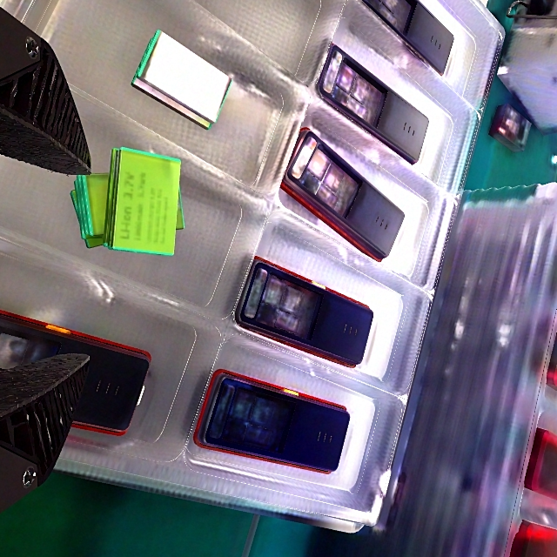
Taking depth into account, the point at <289, 540> and the green battery @ <139, 194> are 375mm apart.
The image puts the white battery @ <175, 63> at a depth of 317mm.
The green battery @ <139, 194> has a depth from the camera of 275mm.
The distance from the camera to the point at <289, 540> is 482mm.
In this photo, of the point at <251, 302> and the point at <434, 279>, the one closer to the camera is the point at <251, 302>.
